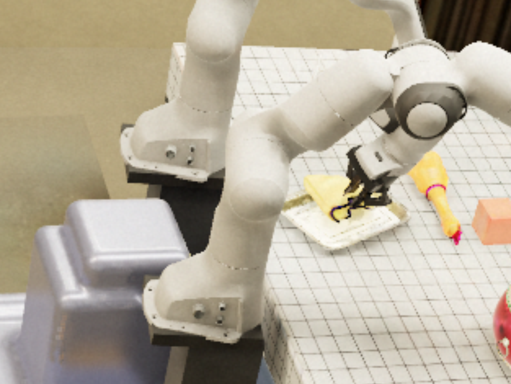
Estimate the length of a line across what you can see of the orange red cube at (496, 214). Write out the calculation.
Actual span ≈ 9.8 cm
Opposite edges: (496, 197), (496, 245)
Span in pixels = 245 - 197 = 48 px
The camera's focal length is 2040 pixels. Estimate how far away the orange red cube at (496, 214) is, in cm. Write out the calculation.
Depth = focal length · actual span / span in pixels = 2040 · 9.8 / 48 = 416.5 cm
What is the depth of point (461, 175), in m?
4.352
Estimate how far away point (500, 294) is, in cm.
404.7
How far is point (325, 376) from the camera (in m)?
3.723
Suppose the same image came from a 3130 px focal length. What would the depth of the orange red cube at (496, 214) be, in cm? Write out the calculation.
Depth = focal length · actual span / span in pixels = 3130 · 9.8 / 48 = 639.0 cm
